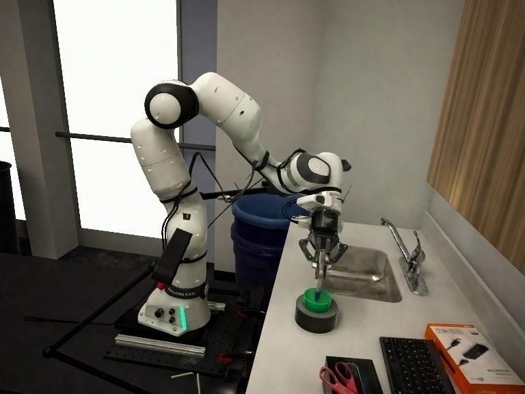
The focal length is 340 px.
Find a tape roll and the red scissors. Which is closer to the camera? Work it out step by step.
Tape roll: at (323, 321), depth ≈ 91.4 cm
Red scissors: at (349, 384), depth ≈ 67.2 cm
Depths: 67.2 < 91.4
Closer: red scissors
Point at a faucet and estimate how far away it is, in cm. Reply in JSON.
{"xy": [403, 250], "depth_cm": 126.3}
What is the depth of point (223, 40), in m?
2.102
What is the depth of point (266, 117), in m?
2.201
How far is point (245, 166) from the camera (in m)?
2.325
